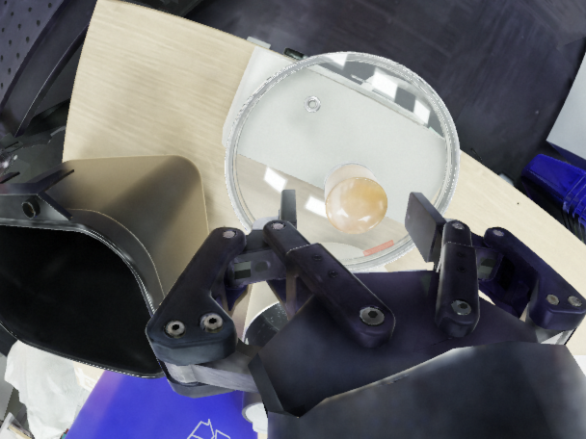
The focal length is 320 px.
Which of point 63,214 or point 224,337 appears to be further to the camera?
point 63,214

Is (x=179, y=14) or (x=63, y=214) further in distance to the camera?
(x=179, y=14)

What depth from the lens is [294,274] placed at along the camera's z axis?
0.10 m

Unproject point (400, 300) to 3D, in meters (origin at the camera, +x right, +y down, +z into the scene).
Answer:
(0.031, 0.024, 0.086)

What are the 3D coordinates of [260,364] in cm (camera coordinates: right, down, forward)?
(-0.8, 3.4, 6.9)

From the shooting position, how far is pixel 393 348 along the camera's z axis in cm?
7.0

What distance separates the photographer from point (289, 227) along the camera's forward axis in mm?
119

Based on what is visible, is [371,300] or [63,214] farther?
[63,214]

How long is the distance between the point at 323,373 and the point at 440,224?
0.09 meters

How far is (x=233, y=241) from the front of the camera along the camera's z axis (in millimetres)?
110

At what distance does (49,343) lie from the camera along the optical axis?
0.20 m

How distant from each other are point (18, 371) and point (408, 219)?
3.351 feet

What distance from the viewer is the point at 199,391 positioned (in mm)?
79

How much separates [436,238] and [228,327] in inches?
3.92

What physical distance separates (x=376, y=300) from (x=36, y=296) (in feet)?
1.02

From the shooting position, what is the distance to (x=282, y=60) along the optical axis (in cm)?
18.7

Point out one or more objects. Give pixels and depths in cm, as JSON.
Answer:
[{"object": "black bin", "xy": [45, 271], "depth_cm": 24.9}]

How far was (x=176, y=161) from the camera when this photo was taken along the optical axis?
0.24 metres
